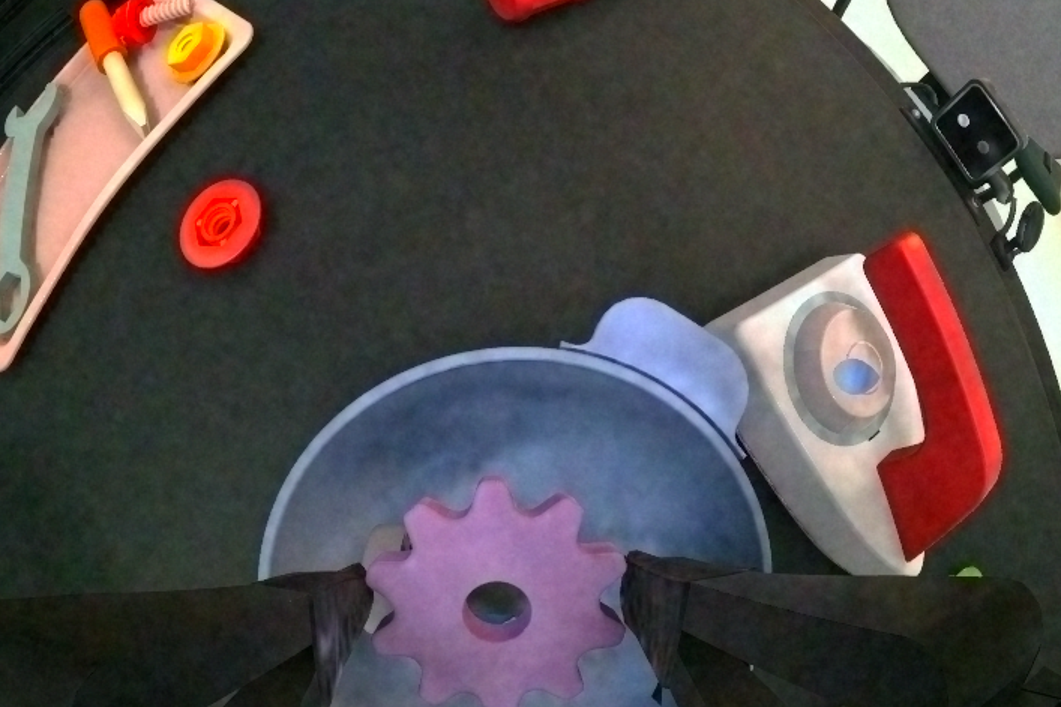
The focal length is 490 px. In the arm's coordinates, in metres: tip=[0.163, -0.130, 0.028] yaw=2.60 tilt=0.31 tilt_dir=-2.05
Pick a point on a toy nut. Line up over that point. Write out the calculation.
Toy nut: pixel (182, 54)
Spot straight below the gripper: (497, 538)
Gap right in the picture ≈ -0.150 m
Gap up in the picture ≈ 0.203 m
Picture right, in the arm's axes = (cos(yaw), sin(yaw)) = (cos(2.60), sin(2.60)) = (-0.857, 0.516)
Picture up, in the arm's axes = (-sin(yaw), cos(yaw)) = (-0.516, -0.857)
Move = gap right × picture right + gap up × picture up = -0.150 × (-0.857, 0.516) + 0.203 × (-0.516, -0.857) = (0.024, -0.251) m
Goal = tip + move = (0.163, -0.130) + (0.024, -0.251) = (0.187, -0.381) m
Distance to move = √(0.024² + (-0.251)²) = 0.252 m
Lined up before moving (within 0.02 m)? 0.252 ≥ 0.02, so no
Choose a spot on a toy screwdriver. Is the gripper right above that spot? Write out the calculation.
Toy screwdriver: pixel (107, 60)
Spot straight below the gripper: (497, 538)
Gap right in the picture ≈ -0.208 m
Gap up in the picture ≈ 0.216 m
Picture right, in the arm's axes = (cos(yaw), sin(yaw)) = (cos(2.60), sin(2.60)) = (-0.857, 0.516)
Picture up, in the arm's axes = (-sin(yaw), cos(yaw)) = (-0.516, -0.857)
Move = gap right × picture right + gap up × picture up = -0.208 × (-0.857, 0.516) + 0.216 × (-0.516, -0.857) = (0.067, -0.292) m
Goal = tip + move = (0.163, -0.130) + (0.067, -0.292) = (0.230, -0.422) m
Distance to move = √(0.067² + (-0.292)²) = 0.300 m
Lined up (within 0.02 m)? 0.300 ≥ 0.02, so no
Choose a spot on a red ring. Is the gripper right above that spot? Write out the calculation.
Red ring: pixel (237, 195)
Spot straight below the gripper: (497, 538)
Gap right in the picture ≈ -0.096 m
Gap up in the picture ≈ 0.117 m
Picture right, in the arm's axes = (cos(yaw), sin(yaw)) = (cos(2.60), sin(2.60)) = (-0.857, 0.516)
Picture up, in the arm's axes = (-sin(yaw), cos(yaw)) = (-0.516, -0.857)
Move = gap right × picture right + gap up × picture up = -0.096 × (-0.857, 0.516) + 0.117 × (-0.516, -0.857) = (0.022, -0.150) m
Goal = tip + move = (0.163, -0.130) + (0.022, -0.150) = (0.185, -0.280) m
Distance to move = √(0.022² + (-0.150)²) = 0.152 m
Lined up (within 0.02 m)? 0.152 ≥ 0.02, so no
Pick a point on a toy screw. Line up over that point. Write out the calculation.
Toy screw: pixel (135, 20)
Spot straight below the gripper: (497, 538)
Gap right in the picture ≈ -0.198 m
Gap up in the picture ≈ 0.243 m
Picture right, in the arm's axes = (cos(yaw), sin(yaw)) = (cos(2.60), sin(2.60)) = (-0.857, 0.516)
Picture up, in the arm's axes = (-sin(yaw), cos(yaw)) = (-0.516, -0.857)
Move = gap right × picture right + gap up × picture up = -0.198 × (-0.857, 0.516) + 0.243 × (-0.516, -0.857) = (0.044, -0.310) m
Goal = tip + move = (0.163, -0.130) + (0.044, -0.310) = (0.207, -0.440) m
Distance to move = √(0.044² + (-0.310)²) = 0.313 m
Lined up before moving (within 0.02 m)? 0.313 ≥ 0.02, so no
